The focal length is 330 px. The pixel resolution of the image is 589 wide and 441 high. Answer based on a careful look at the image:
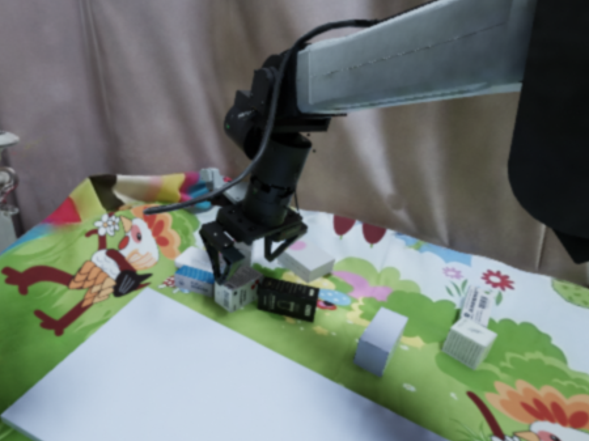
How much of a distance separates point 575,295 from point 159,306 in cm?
61.4

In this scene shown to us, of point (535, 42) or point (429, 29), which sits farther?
point (429, 29)

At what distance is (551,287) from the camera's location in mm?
563

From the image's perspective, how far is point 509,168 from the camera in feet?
0.560

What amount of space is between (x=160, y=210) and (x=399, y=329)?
1.052 feet

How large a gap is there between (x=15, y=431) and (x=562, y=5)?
47.2 cm

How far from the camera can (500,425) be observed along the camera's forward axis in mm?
367

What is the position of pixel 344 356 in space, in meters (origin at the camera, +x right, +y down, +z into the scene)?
(0.060, 0.174, 0.422)

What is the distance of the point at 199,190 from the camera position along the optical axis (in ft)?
2.246

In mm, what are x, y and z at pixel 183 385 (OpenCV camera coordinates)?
(-119, 176, 328)

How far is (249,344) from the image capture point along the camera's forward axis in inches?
15.68

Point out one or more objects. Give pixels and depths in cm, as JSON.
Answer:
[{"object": "black box", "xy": [275, 302], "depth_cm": 47.2}, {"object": "white cube box", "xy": [467, 336], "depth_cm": 43.3}, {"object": "colourful cloth", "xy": [143, 191], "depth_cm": 58.9}]

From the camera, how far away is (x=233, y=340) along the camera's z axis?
1.313 feet

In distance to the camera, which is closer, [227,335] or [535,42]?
[535,42]

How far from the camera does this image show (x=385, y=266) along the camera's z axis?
0.613 meters

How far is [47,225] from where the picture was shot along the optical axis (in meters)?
0.457

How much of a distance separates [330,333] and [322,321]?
25 mm

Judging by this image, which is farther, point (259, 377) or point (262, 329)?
point (262, 329)
